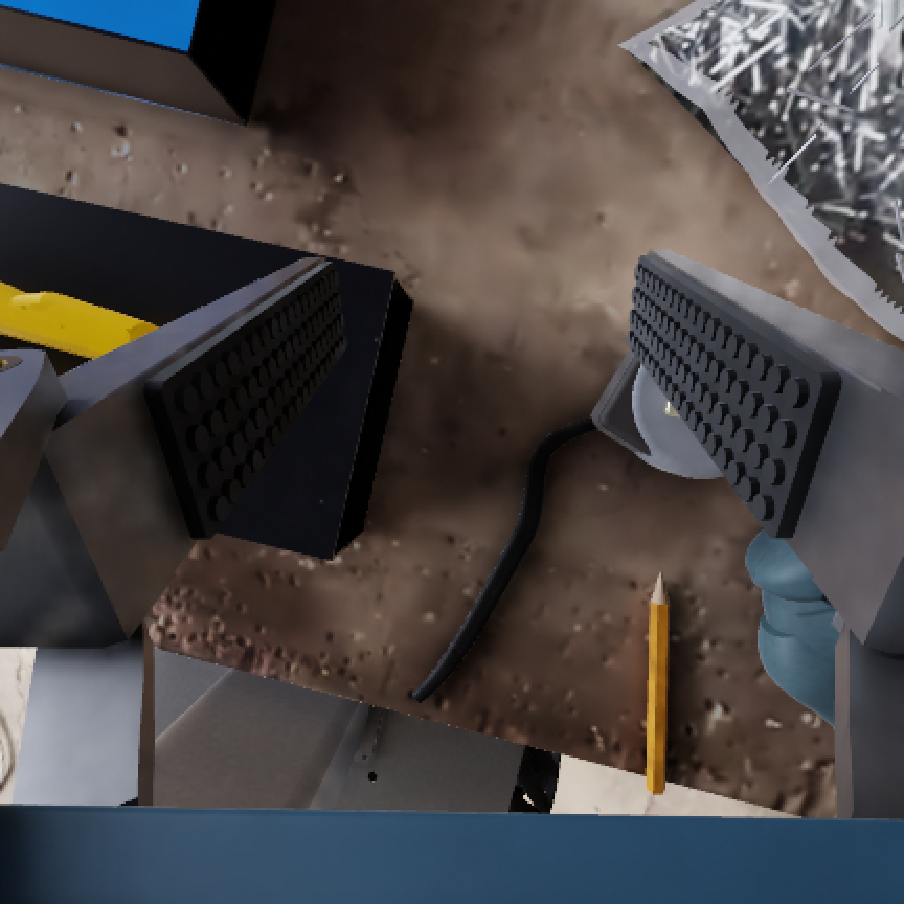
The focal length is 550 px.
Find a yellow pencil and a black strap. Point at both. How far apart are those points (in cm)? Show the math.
Yellow pencil: pixel (656, 746), depth ≈ 21.4 cm
Black strap: pixel (499, 580), depth ≈ 21.6 cm
Offset across the image ≈ 8.9 cm
Depth offset = 21.6 − 21.4 = 0.2 cm
Total distance = √(offset across the image² + depth offset²) = √(8.9² + 0.2²) = 8.9 cm
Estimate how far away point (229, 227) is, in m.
0.218
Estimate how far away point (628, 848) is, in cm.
1.7
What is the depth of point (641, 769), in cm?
22.2
